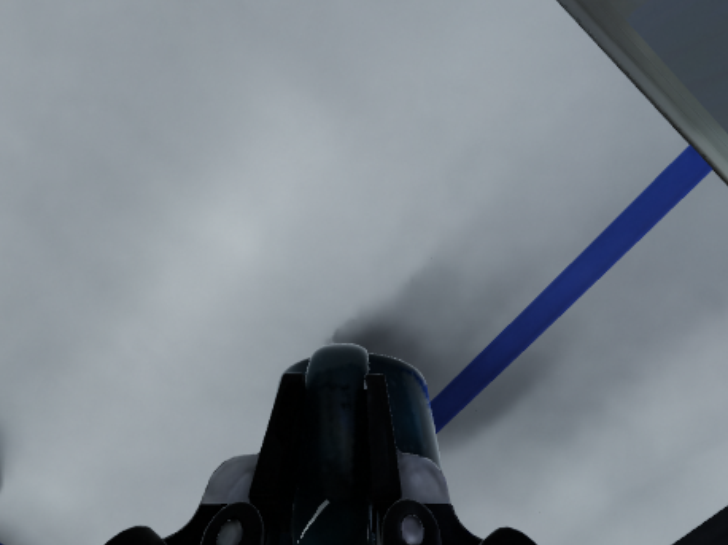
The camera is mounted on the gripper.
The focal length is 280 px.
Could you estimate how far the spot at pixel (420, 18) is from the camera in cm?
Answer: 16.9
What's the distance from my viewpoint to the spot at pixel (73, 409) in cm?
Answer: 21.3
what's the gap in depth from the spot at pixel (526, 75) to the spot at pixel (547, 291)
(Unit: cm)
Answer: 2.7
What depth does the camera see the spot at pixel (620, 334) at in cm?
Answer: 21.2
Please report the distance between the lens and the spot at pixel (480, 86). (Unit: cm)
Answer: 17.7
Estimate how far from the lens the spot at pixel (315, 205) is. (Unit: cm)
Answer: 18.8
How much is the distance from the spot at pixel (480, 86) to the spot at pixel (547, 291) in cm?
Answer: 14.4
